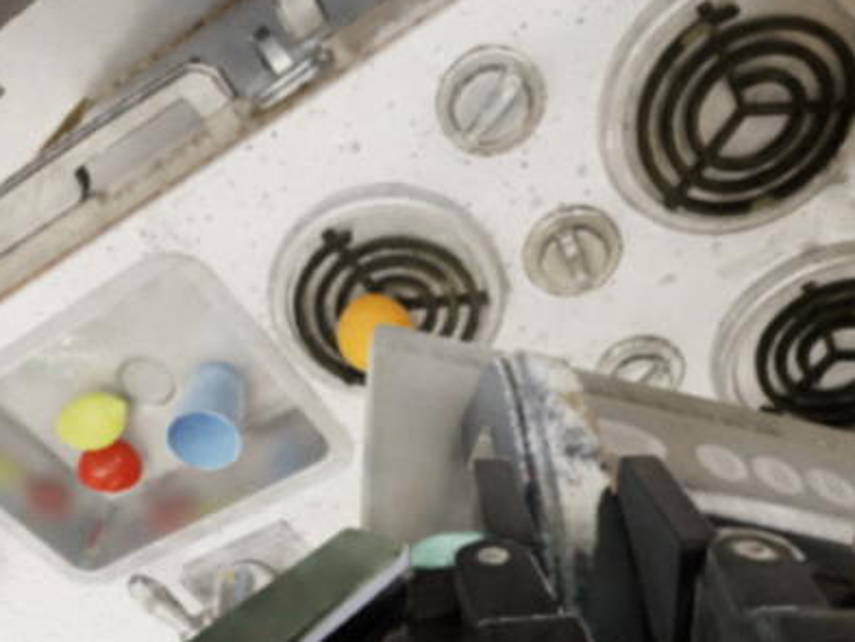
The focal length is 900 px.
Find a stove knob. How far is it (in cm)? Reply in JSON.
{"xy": [497, 101], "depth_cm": 42.3}
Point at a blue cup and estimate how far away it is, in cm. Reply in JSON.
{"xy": [216, 394], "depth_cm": 58.6}
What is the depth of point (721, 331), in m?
0.518
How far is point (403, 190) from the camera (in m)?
0.465
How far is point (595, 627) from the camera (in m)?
0.138
